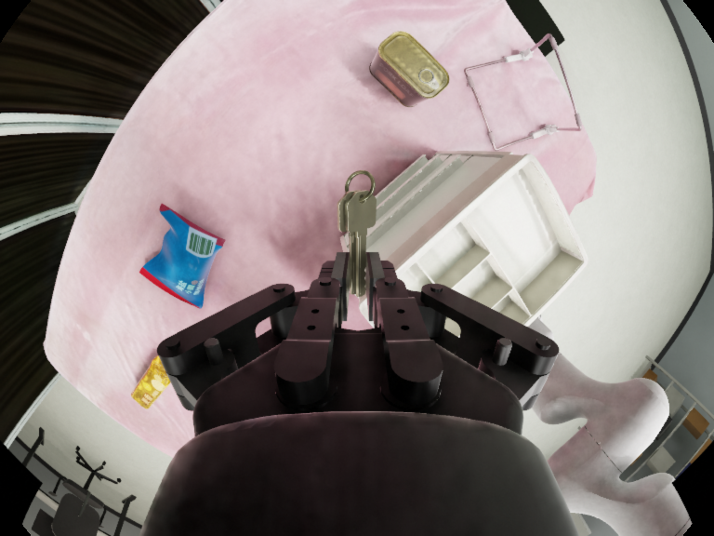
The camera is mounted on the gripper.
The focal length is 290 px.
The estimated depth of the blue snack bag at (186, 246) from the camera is 37.5 centimeters.
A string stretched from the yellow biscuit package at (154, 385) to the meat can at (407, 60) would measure 71.2 centimeters.
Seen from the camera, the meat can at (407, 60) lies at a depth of 29.2 centimeters.
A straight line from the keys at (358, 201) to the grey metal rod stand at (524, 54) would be 48.7 centimeters long.
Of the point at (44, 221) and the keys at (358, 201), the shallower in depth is the keys at (358, 201).
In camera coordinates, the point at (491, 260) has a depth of 24.8 centimeters.
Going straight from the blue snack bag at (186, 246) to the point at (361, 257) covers 33.6 centimeters.
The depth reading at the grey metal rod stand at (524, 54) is 34.6 centimeters.
